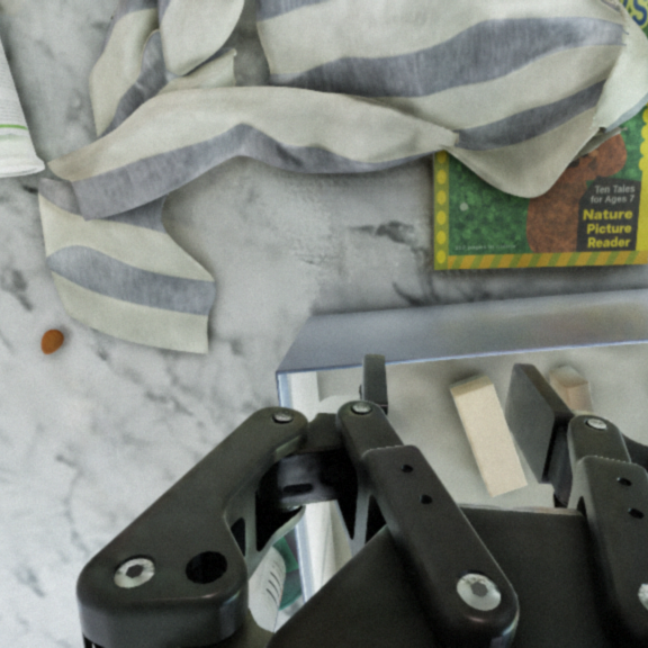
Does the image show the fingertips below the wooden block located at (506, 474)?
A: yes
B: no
B
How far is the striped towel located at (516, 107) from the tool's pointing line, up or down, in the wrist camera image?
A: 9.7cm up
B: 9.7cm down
A
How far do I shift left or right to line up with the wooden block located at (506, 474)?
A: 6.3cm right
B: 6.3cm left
A
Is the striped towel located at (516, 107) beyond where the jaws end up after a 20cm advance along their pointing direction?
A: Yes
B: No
B
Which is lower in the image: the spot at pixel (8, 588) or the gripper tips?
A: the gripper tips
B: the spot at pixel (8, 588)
B
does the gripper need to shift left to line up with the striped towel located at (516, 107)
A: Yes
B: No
B
